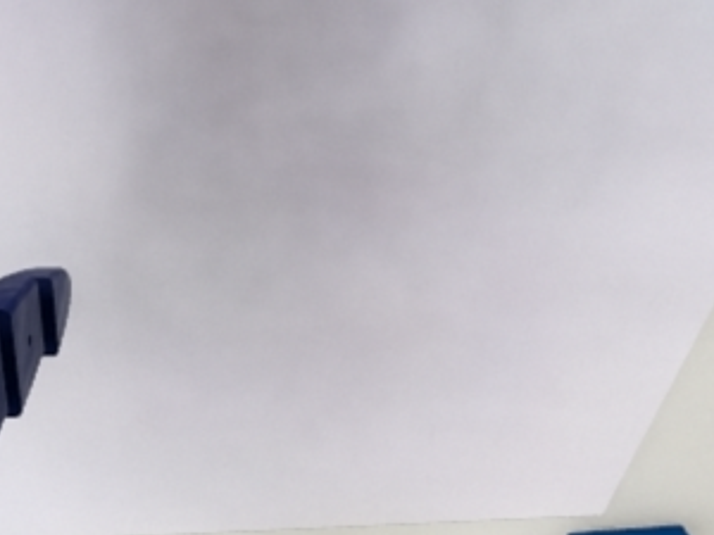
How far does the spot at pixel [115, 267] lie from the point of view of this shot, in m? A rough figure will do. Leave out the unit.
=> 0.11
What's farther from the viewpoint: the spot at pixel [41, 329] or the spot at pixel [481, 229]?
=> spot at pixel [481, 229]
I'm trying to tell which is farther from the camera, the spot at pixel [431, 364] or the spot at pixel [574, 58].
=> spot at pixel [431, 364]
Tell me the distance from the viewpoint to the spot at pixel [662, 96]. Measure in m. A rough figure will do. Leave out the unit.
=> 0.11
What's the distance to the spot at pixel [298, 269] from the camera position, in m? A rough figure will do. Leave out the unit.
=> 0.12
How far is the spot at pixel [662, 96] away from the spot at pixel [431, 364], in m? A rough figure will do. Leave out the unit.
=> 0.07
